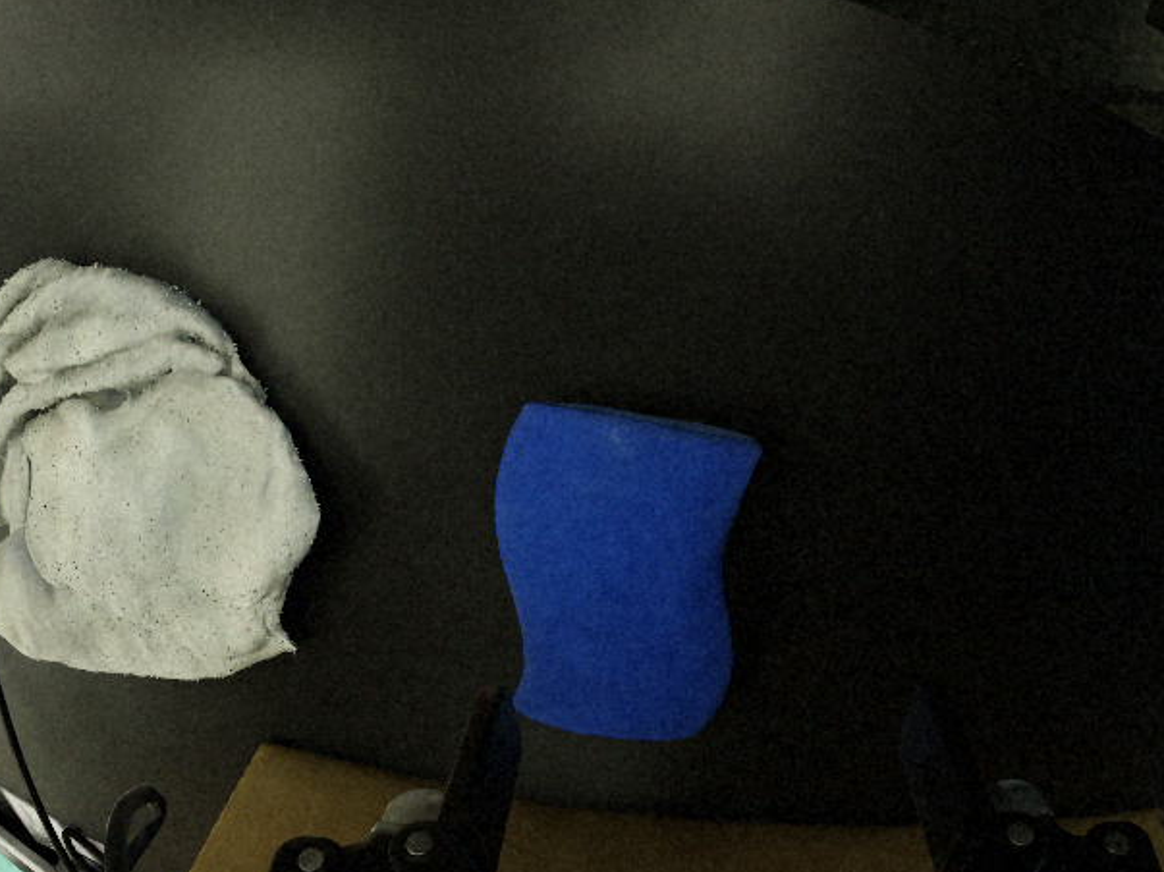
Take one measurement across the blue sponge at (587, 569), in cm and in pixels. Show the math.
Physical size ≈ 6.5 cm
Edge pixels: (501, 558), (723, 588)
Size in the image = sqrt((723 - 501)^2 + (588 - 558)^2) = 224 px
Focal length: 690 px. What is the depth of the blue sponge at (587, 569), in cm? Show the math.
Depth = focal length * physical size / size in the image = 690 * 6.5 / 224 = 20.0 cm
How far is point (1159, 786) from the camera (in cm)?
28.2
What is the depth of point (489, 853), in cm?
11.5
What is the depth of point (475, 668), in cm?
24.1
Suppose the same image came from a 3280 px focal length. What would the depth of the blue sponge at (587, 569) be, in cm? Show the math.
Depth = focal length * physical size / size in the image = 3280 * 6.5 / 224 = 95.2 cm
